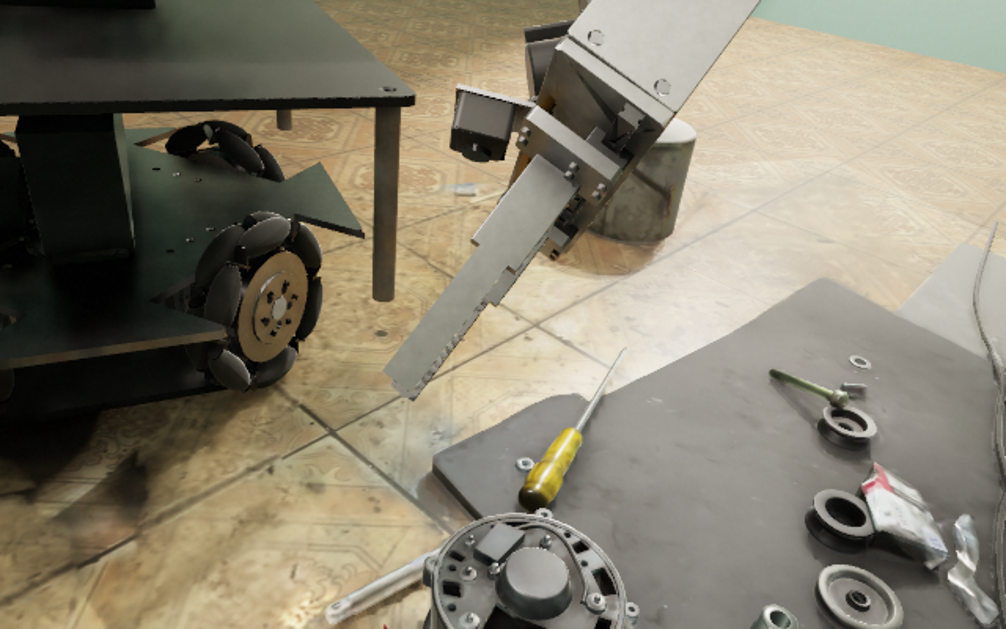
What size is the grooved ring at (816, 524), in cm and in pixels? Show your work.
True size: about 5.3 cm
Edges: (811, 507), (869, 536)
Apparent size = sqrt((869 - 811)^2 + (536 - 507)^2) = 65 px
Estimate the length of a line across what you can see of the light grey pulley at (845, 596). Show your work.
True size: about 6.4 cm
Edges: (814, 596), (895, 596)
Apparent size = 895 - 814 = 81 px
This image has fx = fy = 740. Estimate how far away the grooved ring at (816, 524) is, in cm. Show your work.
Distance = focal length * true size / apparent size = 740 * 5.3 / 65 = 60.3 cm
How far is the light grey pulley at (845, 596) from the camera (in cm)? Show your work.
Distance = focal length * true size / apparent size = 740 * 6.4 / 81 = 58.5 cm
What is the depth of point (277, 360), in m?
0.739
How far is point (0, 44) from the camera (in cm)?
55.0
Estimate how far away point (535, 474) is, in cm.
62.2
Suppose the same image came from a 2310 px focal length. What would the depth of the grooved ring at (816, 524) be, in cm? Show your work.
Distance = focal length * true size / apparent size = 2310 * 5.3 / 65 = 188.4 cm
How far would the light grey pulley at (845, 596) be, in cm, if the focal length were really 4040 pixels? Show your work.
Distance = focal length * true size / apparent size = 4040 * 6.4 / 81 = 319.2 cm
